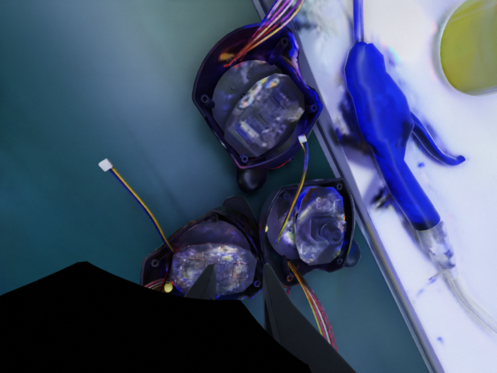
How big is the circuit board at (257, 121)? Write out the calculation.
Actual size ≈ 6.4 cm
Opposite edges: (232, 147), (295, 84)
Apparent size = √((295 - 232)² + (147 - 84)²) = 89 px
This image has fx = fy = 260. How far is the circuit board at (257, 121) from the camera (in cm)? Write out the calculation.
Depth = focal length · actual size / apparent size = 260 · 6.4 / 89 = 18.7 cm
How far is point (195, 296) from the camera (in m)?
0.094
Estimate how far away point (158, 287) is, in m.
0.194
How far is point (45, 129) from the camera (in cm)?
18.9
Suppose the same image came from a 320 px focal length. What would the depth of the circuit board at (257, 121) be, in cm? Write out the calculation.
Depth = focal length · actual size / apparent size = 320 · 6.4 / 89 = 23.0 cm
